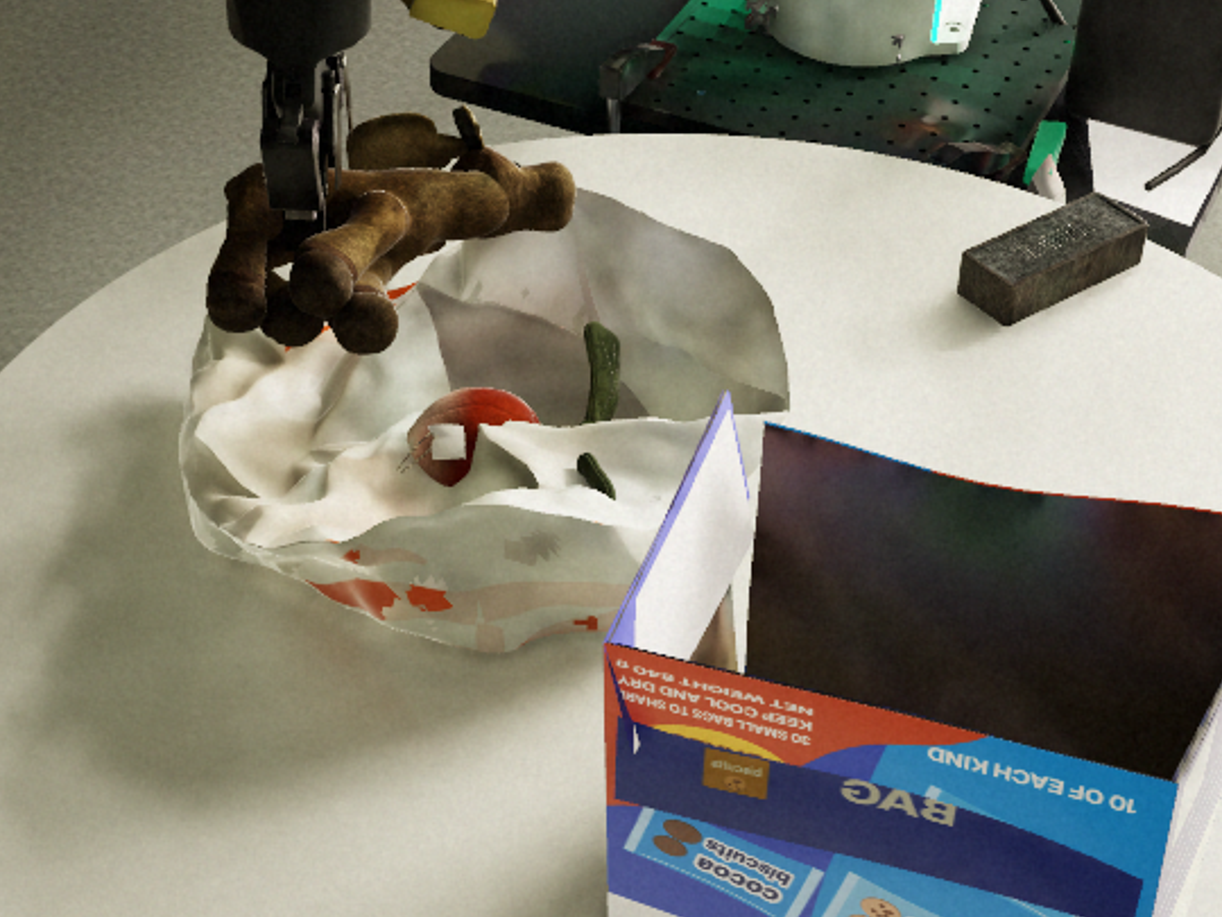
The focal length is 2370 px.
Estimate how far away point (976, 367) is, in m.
1.467
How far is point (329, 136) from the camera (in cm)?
123.6
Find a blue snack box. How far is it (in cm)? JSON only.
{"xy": [996, 755], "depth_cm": 91.5}
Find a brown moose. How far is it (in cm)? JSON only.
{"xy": [399, 213], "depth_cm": 126.4}
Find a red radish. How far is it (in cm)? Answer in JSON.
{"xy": [444, 422], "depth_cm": 128.7}
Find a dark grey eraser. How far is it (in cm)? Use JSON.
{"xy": [1033, 250], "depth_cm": 151.3}
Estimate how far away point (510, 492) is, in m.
1.212
